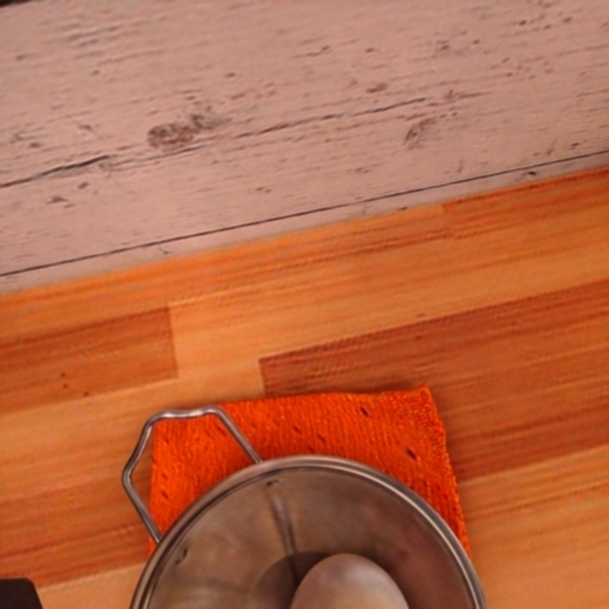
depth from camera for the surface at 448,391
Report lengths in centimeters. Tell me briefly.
From the lens, the surface at 448,391 is about 19.1 centimeters away.

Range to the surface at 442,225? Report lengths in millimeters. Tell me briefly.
Looking through the camera, the surface at 442,225 is about 213 millimeters away.

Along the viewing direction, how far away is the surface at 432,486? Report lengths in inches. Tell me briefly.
The surface at 432,486 appears at a camera distance of 6.7 inches.

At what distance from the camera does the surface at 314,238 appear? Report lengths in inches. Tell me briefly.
The camera is separated from the surface at 314,238 by 8.3 inches.

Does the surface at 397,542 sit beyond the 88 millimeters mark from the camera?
yes

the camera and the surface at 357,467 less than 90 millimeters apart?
no

